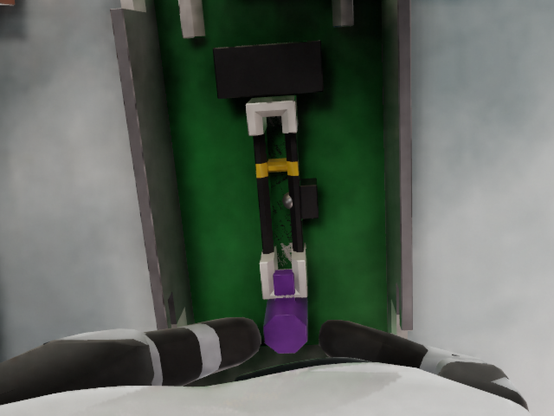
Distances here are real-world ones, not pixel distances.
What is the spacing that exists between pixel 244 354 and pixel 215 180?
5.4cm

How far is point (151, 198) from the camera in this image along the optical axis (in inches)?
5.69

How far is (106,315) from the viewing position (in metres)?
0.189

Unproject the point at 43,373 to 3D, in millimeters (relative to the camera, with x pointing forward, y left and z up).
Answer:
(86, 35, -25)

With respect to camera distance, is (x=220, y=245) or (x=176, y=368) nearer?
(x=176, y=368)

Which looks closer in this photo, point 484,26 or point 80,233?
point 484,26

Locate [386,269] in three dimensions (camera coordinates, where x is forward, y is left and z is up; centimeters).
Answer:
(17.5, -3.4, -1.9)

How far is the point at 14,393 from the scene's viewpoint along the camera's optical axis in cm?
7.8

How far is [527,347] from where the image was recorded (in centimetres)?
18.4

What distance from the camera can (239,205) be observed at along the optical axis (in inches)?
6.77

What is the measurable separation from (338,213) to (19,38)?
4.17 inches

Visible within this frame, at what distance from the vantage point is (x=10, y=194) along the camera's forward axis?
17.8 cm

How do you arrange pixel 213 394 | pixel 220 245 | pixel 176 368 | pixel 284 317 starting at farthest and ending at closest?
pixel 220 245
pixel 284 317
pixel 176 368
pixel 213 394

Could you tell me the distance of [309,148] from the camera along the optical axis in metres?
0.166

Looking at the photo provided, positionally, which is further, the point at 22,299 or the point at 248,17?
the point at 22,299

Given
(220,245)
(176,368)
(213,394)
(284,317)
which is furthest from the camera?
(220,245)

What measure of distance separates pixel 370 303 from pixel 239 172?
0.058 m

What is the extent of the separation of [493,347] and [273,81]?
113mm

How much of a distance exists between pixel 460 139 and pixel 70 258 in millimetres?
127

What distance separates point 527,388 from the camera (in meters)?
0.188

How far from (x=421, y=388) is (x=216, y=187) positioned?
0.360 ft

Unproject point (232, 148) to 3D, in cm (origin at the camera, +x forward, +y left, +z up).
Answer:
(16.7, 1.3, 1.7)

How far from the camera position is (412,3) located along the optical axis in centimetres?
15.6
